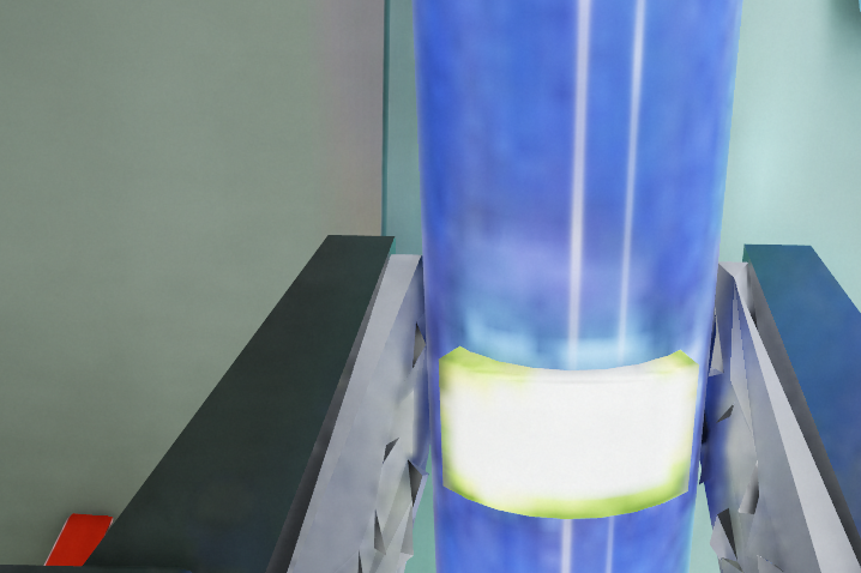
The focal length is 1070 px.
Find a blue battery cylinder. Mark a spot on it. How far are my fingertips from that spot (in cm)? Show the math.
Where the fingertips would meet: pixel (566, 354), depth ~ 7.3 cm
Blue battery cylinder: pixel (574, 260), depth ~ 5.5 cm
Ahead = object depth - fingertip depth = 5.5 - 7.3 = -1.8 cm
Right of the fingertips ~ 0.0 cm
Down from the fingertips ~ -0.5 cm
Total distance = sqrt(ahead**2 + right**2 + down**2) = sqrt((-1.8)**2 + 0.0**2 + (-0.5)**2) = 1.9 cm
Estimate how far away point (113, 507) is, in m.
1.041
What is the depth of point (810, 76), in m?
0.105
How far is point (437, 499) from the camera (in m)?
0.068
